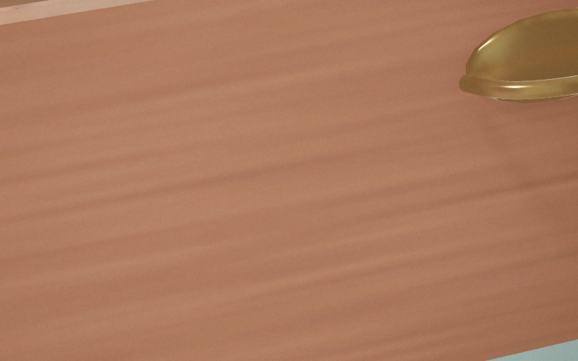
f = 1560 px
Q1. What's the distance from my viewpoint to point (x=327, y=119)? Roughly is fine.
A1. 18 inches

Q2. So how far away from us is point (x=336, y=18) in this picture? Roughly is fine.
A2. 17 inches

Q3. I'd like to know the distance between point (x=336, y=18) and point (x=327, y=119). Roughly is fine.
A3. 1 inch

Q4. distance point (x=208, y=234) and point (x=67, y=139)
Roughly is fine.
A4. 2 inches

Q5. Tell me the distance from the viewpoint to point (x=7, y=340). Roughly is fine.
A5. 17 inches

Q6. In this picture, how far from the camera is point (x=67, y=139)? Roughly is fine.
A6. 17 inches

